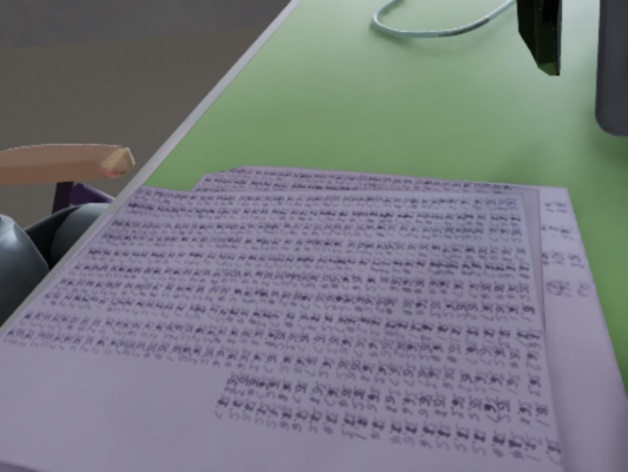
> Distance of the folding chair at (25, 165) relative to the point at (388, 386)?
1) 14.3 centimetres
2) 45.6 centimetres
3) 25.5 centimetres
2
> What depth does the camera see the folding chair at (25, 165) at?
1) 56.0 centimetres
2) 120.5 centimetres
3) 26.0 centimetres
1
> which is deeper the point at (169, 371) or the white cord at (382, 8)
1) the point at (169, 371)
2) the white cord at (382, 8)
2
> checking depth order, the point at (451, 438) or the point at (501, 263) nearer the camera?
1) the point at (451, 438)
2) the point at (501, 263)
1
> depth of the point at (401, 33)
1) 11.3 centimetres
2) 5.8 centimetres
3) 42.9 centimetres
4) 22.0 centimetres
3
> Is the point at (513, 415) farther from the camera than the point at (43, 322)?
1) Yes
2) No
2
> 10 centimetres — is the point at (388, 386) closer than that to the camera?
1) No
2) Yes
1
